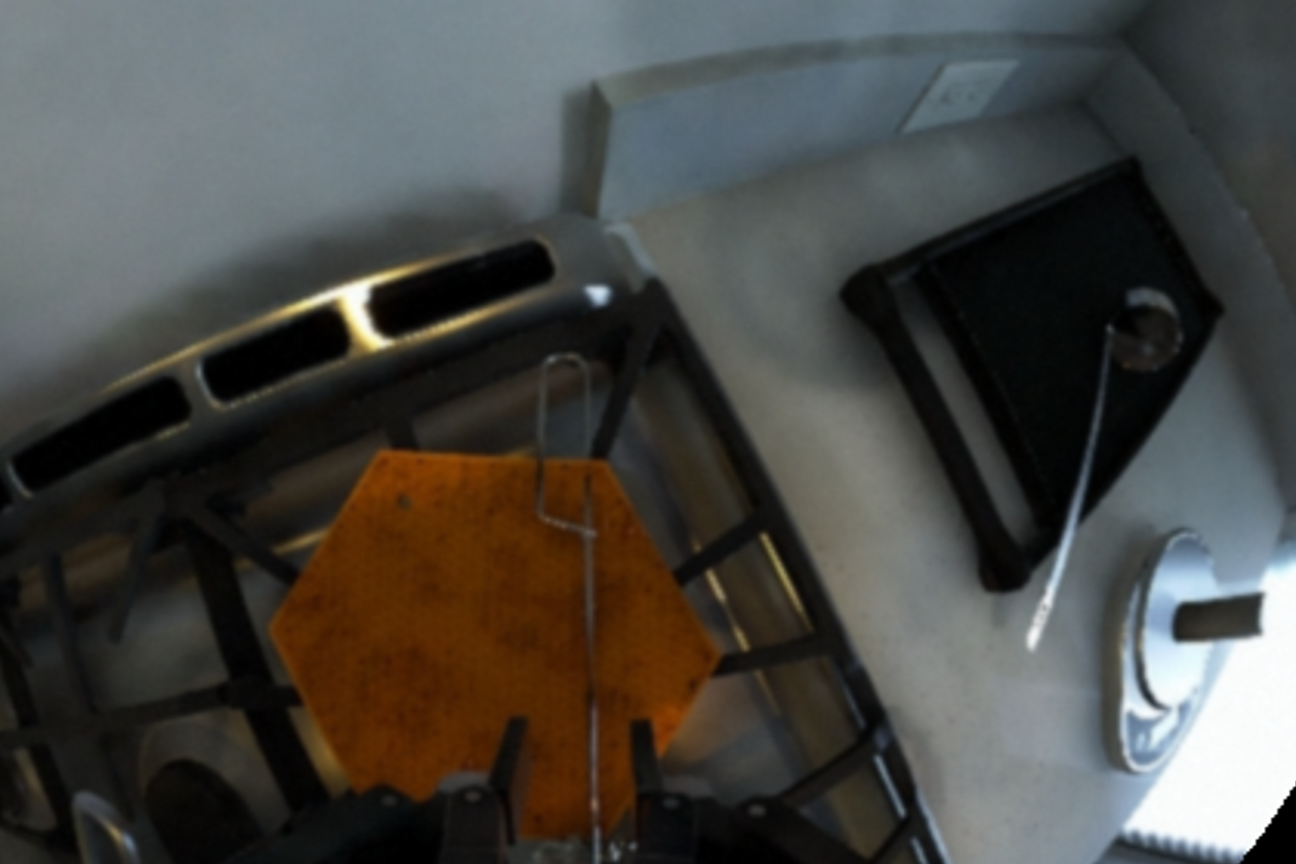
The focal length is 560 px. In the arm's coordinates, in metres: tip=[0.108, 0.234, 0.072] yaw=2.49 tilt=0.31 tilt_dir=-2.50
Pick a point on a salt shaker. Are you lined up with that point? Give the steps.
Salt shaker: at (1183, 621)
Where the gripper would land: (574, 697)
Error right in the image ≈ 0.429 m
Error up in the image ≈ -0.044 m (measured in the arm's xy plane; from this camera angle, the point appears above the landing spot)
Image right, in the arm's axes = (cos(yaw), sin(yaw)) = (cos(2.49), sin(2.49)) = (-0.795, 0.606)
Image up, in the arm's axes = (-sin(yaw), cos(yaw)) = (-0.606, -0.795)
Move = error right × image right + error up × image up = 0.429 × (-0.795, 0.606) + (-0.044) × (-0.606, -0.795) = (-0.314, 0.295) m
New position = tip + move = (0.108, 0.234) + (-0.314, 0.295) = (-0.206, 0.529) m
Distance to move = √((-0.314)² + 0.295²) = 0.431 m
Lined up (within 0.02 m)? 0.431 ≥ 0.02, so no
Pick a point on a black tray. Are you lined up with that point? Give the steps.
Black tray: at (988, 307)
Where the gripper would land: (574, 697)
Error right in the image ≈ 0.276 m
Error up in the image ≈ 0.204 m
Image right, in the arm's axes = (cos(yaw), sin(yaw)) = (cos(2.49), sin(2.49)) = (-0.795, 0.606)
Image up, in the arm's axes = (-sin(yaw), cos(yaw)) = (-0.606, -0.795)
Move = error right × image right + error up × image up = 0.276 × (-0.795, 0.606) + 0.204 × (-0.606, -0.795) = (-0.343, 0.005) m
New position = tip + move = (0.108, 0.234) + (-0.343, 0.005) = (-0.235, 0.239) m
Distance to move = √((-0.343)² + 0.005²) = 0.343 m
Lined up (within 0.02 m)? 0.343 ≥ 0.02, so no
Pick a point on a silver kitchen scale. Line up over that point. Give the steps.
Silver kitchen scale: at (1155, 671)
Where the gripper would land: (574, 697)
Error right in the image ≈ 0.404 m
Error up in the image ≈ -0.074 m (measured in the arm's xy plane; from this camera angle, the point appears above the landing spot)
Image right, in the arm's axes = (cos(yaw), sin(yaw)) = (cos(2.49), sin(2.49)) = (-0.795, 0.606)
Image up, in the arm's axes = (-sin(yaw), cos(yaw)) = (-0.606, -0.795)
Move = error right × image right + error up × image up = 0.404 × (-0.795, 0.606) + (-0.074) × (-0.606, -0.795) = (-0.276, 0.304) m
New position = tip + move = (0.108, 0.234) + (-0.276, 0.304) = (-0.168, 0.538) m
Distance to move = √((-0.276)² + 0.304²) = 0.411 m
Already lined up (within 0.02 m)? 0.411 ≥ 0.02, so no
